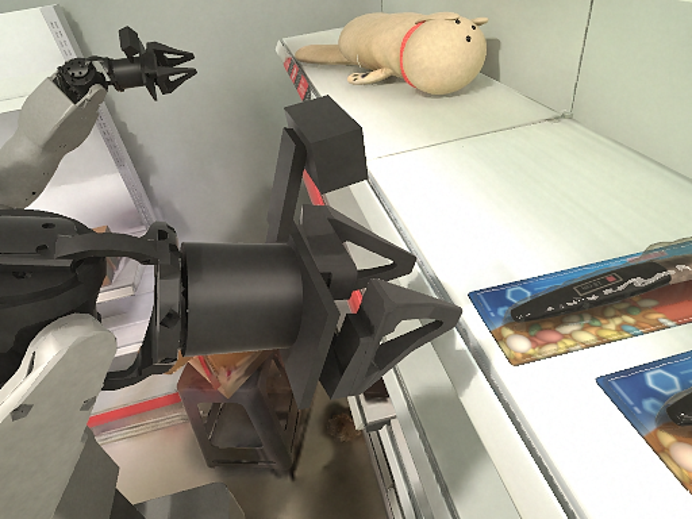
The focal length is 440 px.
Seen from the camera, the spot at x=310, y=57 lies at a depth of 953 mm.
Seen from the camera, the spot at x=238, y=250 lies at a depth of 215 mm.
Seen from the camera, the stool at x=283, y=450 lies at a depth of 1593 mm.
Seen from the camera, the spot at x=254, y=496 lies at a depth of 1582 mm.
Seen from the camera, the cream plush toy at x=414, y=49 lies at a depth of 662 mm.
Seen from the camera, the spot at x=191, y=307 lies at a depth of 192 mm.
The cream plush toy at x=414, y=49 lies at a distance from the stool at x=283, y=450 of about 1420 mm.
